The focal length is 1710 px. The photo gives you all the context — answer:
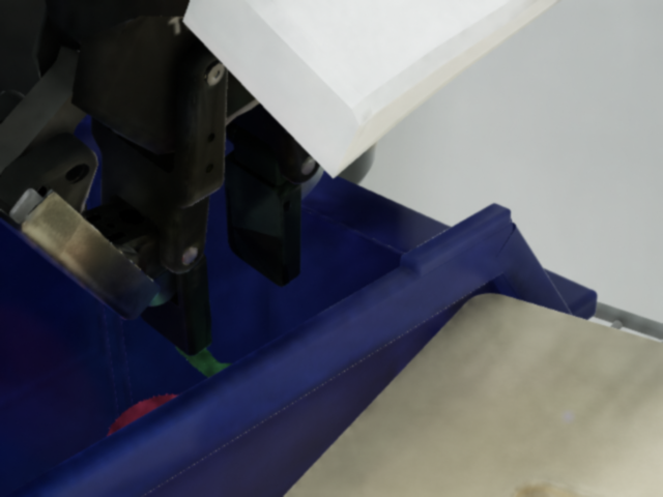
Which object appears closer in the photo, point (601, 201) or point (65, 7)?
point (65, 7)

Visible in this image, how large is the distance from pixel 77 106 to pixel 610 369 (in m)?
0.16

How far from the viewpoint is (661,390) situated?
0.43 m

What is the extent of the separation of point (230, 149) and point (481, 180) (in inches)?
31.16

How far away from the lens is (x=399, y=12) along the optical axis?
266 millimetres

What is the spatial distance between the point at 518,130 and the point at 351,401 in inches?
34.00

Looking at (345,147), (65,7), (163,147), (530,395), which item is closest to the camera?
(345,147)

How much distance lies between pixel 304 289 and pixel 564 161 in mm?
733

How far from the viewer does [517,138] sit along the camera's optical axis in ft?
4.23

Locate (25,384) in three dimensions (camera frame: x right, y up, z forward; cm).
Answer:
(-9.2, -4.1, 51.1)

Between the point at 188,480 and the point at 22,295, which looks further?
the point at 22,295

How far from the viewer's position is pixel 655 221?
4.122ft

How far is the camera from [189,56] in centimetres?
36.7

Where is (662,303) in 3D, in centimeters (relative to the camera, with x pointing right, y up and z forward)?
(24.9, -4.2, 128.6)

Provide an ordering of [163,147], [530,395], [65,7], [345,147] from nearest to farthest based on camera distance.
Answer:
[345,147] < [65,7] < [163,147] < [530,395]

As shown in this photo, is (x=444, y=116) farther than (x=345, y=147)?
Yes

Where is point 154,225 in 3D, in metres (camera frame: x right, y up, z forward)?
(-0.042, 0.006, 0.409)

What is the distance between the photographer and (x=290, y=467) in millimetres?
433

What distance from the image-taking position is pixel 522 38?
4.090ft

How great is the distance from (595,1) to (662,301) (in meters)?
0.24

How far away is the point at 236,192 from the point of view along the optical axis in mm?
451

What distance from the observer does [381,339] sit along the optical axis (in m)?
0.43

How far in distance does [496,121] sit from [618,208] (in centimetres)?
11.3
